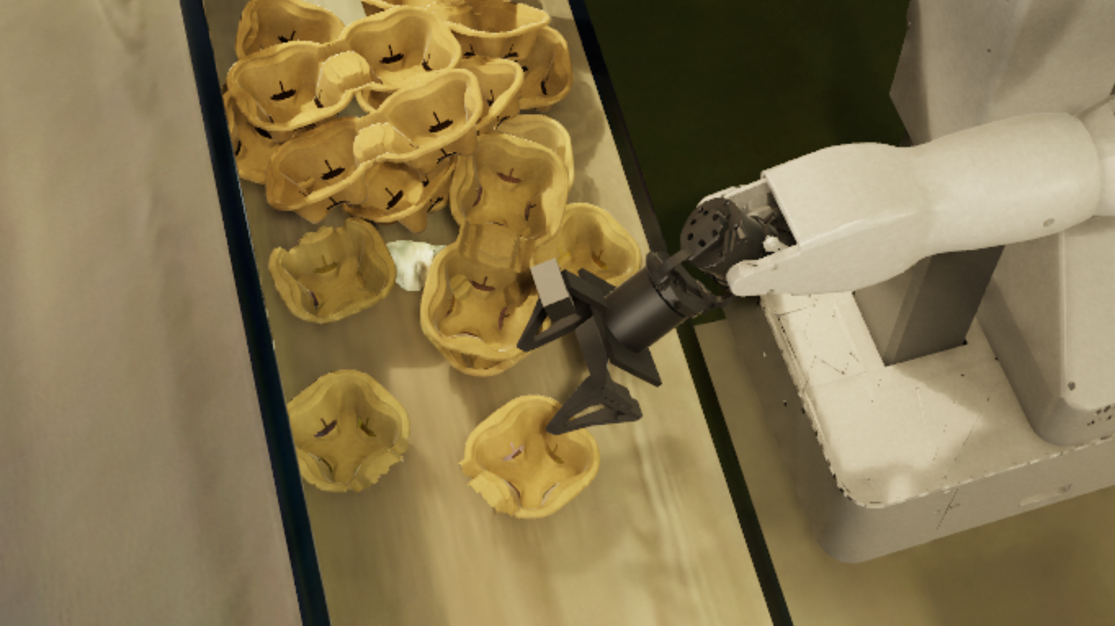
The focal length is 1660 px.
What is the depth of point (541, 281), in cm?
134.3
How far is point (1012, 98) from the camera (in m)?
1.669
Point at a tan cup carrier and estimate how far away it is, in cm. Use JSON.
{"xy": [496, 255], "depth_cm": 153.3}
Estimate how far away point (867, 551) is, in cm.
224.4
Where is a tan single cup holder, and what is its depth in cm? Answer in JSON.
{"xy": [337, 396], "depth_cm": 151.6}
